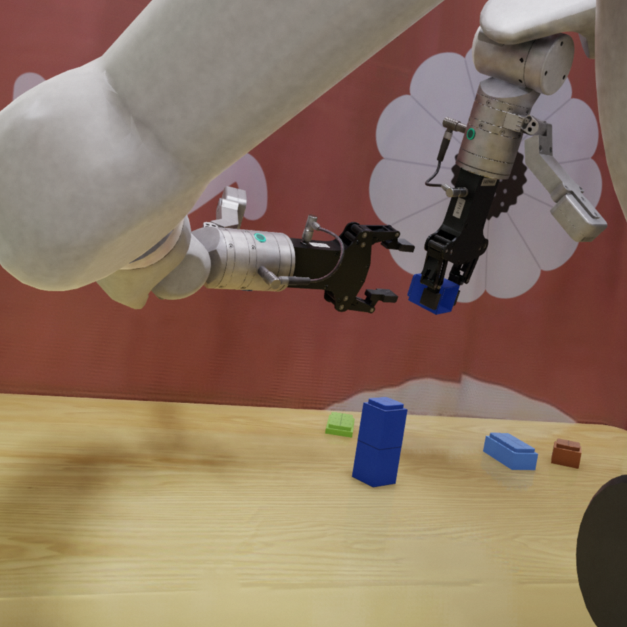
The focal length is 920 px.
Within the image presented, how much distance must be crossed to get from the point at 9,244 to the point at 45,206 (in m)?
0.033

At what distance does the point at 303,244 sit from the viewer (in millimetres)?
900

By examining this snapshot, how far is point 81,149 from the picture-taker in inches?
17.46

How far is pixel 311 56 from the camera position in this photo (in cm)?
43.5

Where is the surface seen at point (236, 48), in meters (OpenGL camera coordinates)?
(-0.035, 0.123, -0.430)

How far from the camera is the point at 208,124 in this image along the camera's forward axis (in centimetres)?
45.2

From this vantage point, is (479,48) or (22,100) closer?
(22,100)

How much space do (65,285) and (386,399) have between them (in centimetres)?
47.2

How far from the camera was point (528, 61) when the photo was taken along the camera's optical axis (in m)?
0.871

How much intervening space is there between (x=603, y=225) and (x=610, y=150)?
36.9 centimetres

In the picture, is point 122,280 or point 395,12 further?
point 122,280

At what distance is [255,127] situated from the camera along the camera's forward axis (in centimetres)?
46.3

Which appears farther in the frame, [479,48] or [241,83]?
[479,48]

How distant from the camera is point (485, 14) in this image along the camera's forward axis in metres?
0.872

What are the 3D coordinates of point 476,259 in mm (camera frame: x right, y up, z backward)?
(179, 59, -1005)

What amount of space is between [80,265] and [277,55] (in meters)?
0.145

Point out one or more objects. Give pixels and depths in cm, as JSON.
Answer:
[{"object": "long blue brick", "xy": [520, 455], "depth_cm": 101.4}, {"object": "dark blue brick", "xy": [386, 430], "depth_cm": 88.6}, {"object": "brown square brick", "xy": [562, 448], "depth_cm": 105.9}]

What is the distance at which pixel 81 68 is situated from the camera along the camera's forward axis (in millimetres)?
468
